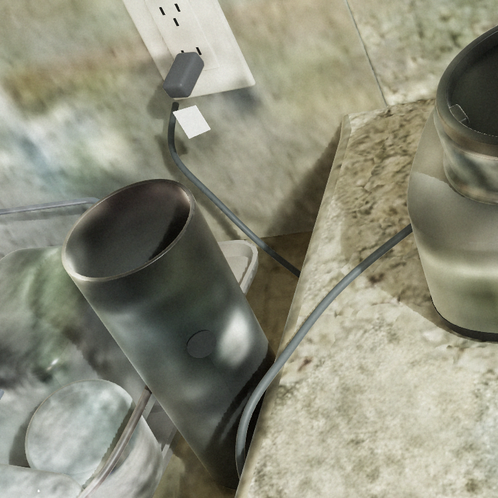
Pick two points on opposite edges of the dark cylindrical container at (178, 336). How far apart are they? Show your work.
True span ≈ 8.1 cm
Edge pixels: (134, 368), (243, 292)
Apparent span = sqrt((243 - 134)^2 + (368 - 292)^2) = 133 px
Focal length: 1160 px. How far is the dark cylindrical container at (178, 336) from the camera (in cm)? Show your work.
Depth = focal length * true span / apparent span = 1160 * 8.1 / 133 = 70.6 cm
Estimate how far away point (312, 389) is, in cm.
66.9
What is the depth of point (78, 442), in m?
0.760
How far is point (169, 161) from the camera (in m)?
0.938
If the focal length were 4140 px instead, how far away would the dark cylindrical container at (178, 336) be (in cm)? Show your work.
Depth = focal length * true span / apparent span = 4140 * 8.1 / 133 = 252.1 cm
